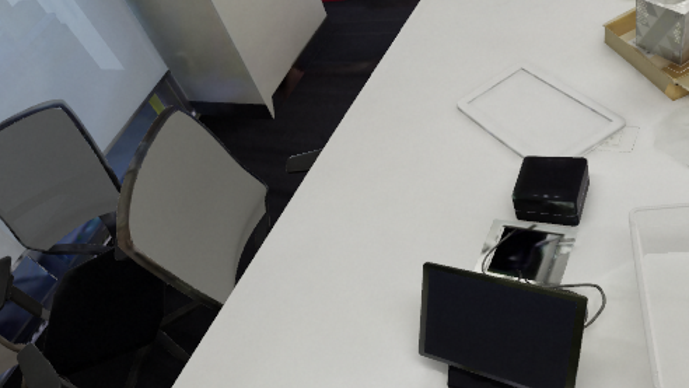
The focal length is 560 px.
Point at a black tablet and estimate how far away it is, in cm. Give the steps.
Pixel: (517, 352)
Edges: (420, 322), (579, 353)
Size in the image = sqrt((579 - 420)^2 + (353 - 322)^2) = 162 px
Real size ≈ 25.2 cm
Depth = focal length * real size / size in the image = 560 * 25.2 / 162 = 87.1 cm
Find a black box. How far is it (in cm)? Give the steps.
Pixel: (551, 195)
Edges: (546, 224), (554, 156)
Size in the image = sqrt((554 - 546)^2 + (224 - 156)^2) = 68 px
Real size ≈ 13.5 cm
Depth = focal length * real size / size in the image = 560 * 13.5 / 68 = 111.2 cm
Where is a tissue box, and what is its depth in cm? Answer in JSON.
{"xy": [678, 32], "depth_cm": 109.3}
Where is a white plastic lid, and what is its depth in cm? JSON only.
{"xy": [569, 116], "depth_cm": 124.4}
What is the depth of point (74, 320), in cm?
197.2
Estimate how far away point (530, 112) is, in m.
1.298
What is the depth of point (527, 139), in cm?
125.7
